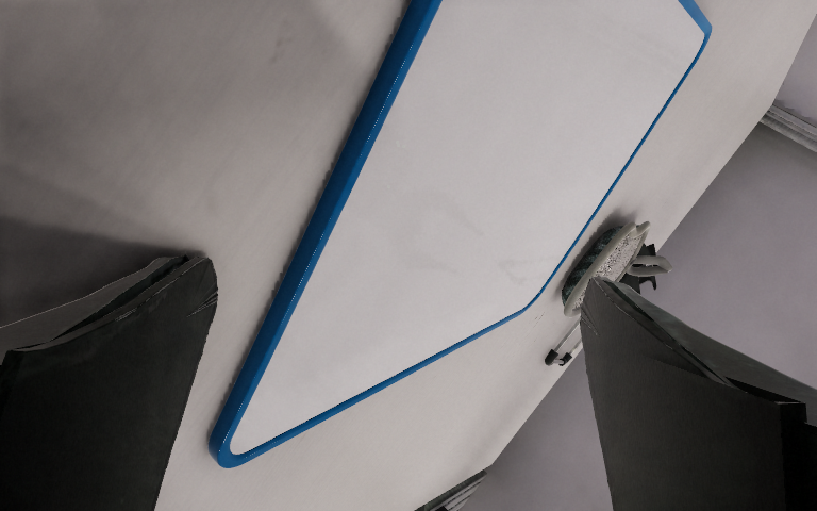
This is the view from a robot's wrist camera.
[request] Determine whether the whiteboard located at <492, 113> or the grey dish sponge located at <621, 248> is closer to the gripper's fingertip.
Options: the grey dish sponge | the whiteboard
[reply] the whiteboard
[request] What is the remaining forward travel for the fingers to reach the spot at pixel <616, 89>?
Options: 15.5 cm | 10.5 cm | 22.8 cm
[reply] 15.5 cm
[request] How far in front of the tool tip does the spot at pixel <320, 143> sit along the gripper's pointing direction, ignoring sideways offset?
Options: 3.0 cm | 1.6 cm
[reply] 3.0 cm
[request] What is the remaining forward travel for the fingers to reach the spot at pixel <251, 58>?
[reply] 2.0 cm
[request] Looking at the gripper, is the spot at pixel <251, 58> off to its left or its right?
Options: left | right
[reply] left
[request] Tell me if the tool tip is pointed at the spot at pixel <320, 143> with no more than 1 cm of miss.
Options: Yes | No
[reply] No
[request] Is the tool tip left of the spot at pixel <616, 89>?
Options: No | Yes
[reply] Yes
